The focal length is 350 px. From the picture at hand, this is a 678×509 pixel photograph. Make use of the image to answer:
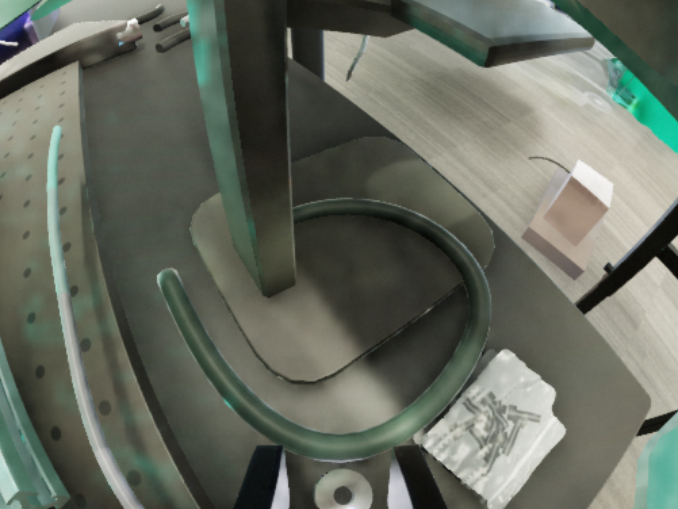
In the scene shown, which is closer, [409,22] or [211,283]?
[409,22]

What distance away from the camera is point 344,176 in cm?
15.2

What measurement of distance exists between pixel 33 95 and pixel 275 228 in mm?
308

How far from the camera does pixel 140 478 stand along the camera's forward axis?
79mm

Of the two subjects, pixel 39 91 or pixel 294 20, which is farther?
pixel 39 91

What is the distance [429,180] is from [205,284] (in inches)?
4.21

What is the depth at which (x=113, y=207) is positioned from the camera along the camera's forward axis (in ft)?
0.487

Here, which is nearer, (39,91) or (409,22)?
(409,22)

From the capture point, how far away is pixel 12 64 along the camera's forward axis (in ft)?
0.704

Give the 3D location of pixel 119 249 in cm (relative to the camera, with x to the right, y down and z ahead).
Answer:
(-9.9, -0.1, 13.6)

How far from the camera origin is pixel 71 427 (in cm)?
8.4

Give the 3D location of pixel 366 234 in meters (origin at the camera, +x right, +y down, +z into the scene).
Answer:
(0.011, -0.008, 0.136)

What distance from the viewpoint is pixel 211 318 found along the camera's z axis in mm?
122

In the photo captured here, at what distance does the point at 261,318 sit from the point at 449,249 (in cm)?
7.5

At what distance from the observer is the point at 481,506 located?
8.7 centimetres

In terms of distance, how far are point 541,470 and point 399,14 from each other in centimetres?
14.3

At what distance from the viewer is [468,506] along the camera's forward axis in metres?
0.087
